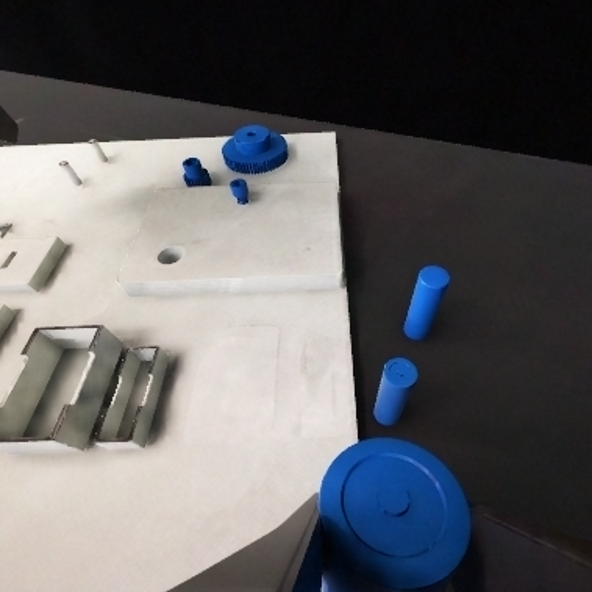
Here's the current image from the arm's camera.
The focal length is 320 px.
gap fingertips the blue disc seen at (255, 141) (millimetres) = 312
